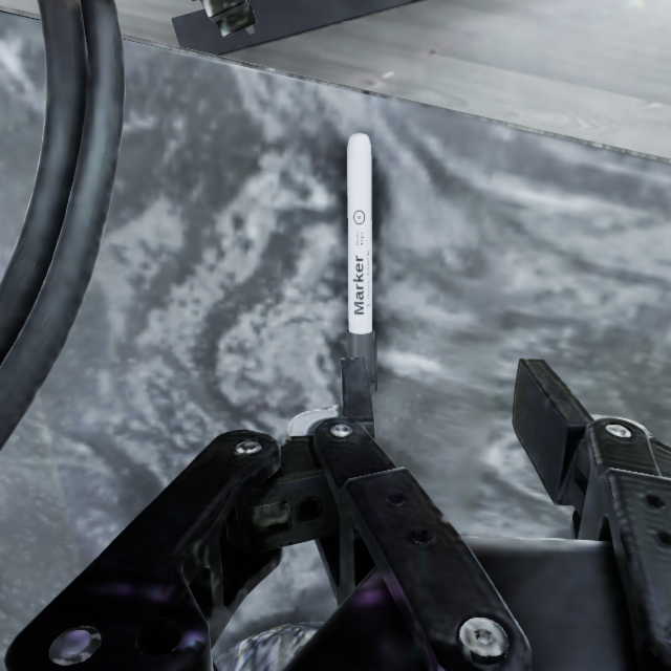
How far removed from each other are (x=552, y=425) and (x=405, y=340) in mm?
153

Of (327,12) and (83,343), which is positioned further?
(327,12)

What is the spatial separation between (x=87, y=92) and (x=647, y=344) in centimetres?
27.8

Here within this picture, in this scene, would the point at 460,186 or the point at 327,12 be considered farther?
the point at 327,12

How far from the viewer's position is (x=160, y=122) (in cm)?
25.9

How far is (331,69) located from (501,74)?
34.2 centimetres

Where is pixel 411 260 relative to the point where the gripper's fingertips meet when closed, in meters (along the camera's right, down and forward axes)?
(0.006, -0.049, 0.108)

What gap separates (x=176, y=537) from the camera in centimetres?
9.2

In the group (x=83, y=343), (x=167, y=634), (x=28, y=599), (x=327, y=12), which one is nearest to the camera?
(x=167, y=634)

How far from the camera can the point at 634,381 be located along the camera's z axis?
296 millimetres

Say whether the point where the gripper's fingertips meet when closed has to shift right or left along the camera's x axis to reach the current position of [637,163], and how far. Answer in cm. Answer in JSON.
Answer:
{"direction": "right", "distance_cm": 10.1}

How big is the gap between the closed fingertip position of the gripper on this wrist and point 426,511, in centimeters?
8.1

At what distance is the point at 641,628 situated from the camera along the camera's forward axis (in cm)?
7.3

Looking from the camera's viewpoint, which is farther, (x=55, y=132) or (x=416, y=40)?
(x=416, y=40)

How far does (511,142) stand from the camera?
0.853 feet

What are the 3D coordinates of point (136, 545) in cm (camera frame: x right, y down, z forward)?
(-2.9, 3.1, 8.9)

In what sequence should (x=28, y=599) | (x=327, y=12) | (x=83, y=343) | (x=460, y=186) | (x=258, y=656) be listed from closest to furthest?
(x=460, y=186)
(x=83, y=343)
(x=258, y=656)
(x=28, y=599)
(x=327, y=12)

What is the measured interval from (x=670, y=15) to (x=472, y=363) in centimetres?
124.1

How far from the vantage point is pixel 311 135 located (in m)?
0.26

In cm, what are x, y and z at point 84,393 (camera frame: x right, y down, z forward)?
(-12.4, 2.9, 30.1)

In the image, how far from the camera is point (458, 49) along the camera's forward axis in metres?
1.21

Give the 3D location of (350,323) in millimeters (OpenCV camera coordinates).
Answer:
(7, -6, 278)

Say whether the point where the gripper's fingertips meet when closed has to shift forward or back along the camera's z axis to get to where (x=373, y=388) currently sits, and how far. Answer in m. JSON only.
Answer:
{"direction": "forward", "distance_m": 0.117}

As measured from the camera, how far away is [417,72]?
1.23 meters

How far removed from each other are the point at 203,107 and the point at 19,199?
0.09m

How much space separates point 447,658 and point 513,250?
0.23 meters

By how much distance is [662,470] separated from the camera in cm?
11.9
